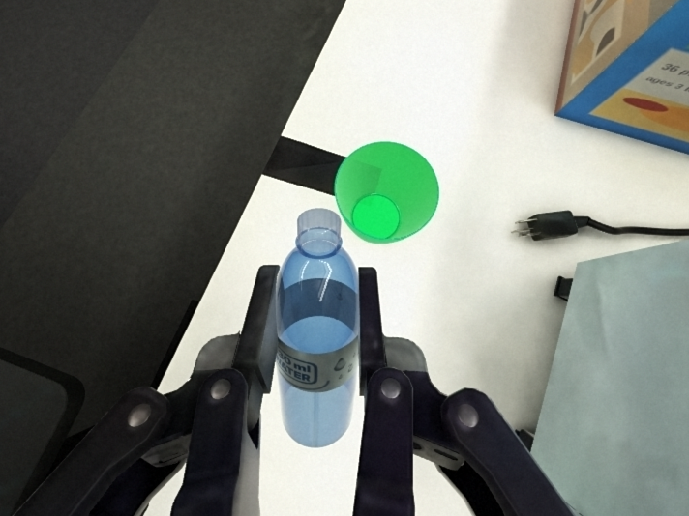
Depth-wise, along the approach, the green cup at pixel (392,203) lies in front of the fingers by 6.8 inches.
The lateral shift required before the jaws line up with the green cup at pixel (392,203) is 2.2 inches to the right.
